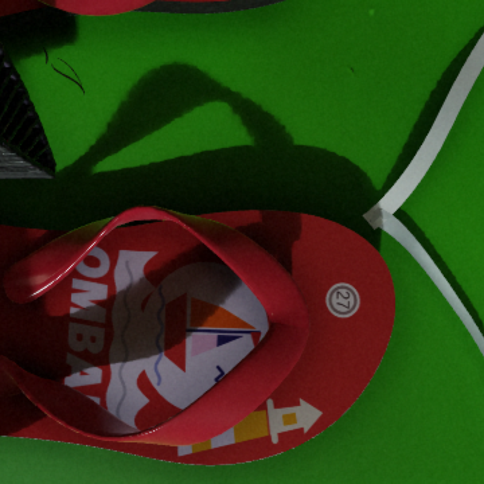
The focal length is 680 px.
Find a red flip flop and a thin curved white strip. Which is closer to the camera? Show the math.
Red flip flop: pixel (124, 340), depth ≈ 20.3 cm
Thin curved white strip: pixel (463, 86), depth ≈ 25.4 cm
Depths: 20.3 < 25.4
Closer: red flip flop
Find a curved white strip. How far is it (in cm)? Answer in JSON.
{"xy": [401, 231], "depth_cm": 24.3}
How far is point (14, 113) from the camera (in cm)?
16.2
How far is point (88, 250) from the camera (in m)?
0.194
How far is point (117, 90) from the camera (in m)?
0.232
